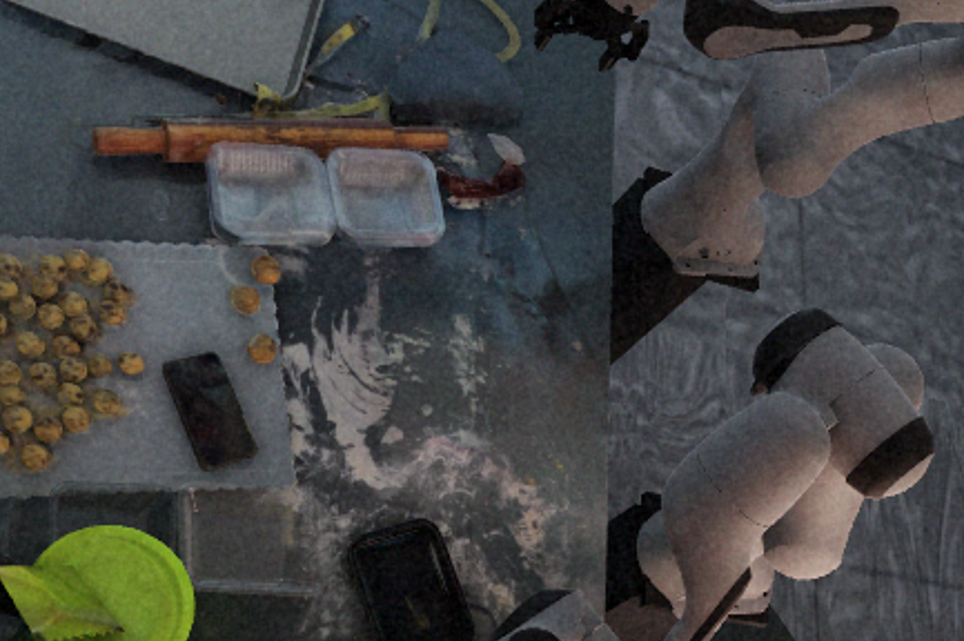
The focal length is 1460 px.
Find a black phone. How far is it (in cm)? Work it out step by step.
Location: (225, 419)
Endpoints: (188, 356), (231, 464)
Span in the image = √((231 − 188)² + (464 − 356)²) = 116 px
Physical span ≈ 15.1 cm
Distance from the camera = focal length × physical span / span in the image = 1460 × 15.1 / 116 = 190.1 cm
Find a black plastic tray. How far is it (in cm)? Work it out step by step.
Location: (415, 555)
Endpoints: (364, 609), (458, 576)
Span in the image = √((458 − 364)² + (609 − 576)²) = 100 px
Physical span ≈ 13.4 cm
Distance from the camera = focal length × physical span / span in the image = 1460 × 13.4 / 100 = 195.6 cm
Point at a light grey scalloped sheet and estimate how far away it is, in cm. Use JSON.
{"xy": [190, 323], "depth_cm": 188.4}
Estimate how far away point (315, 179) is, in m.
1.98
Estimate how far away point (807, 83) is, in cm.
202.4
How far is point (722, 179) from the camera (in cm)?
214.6
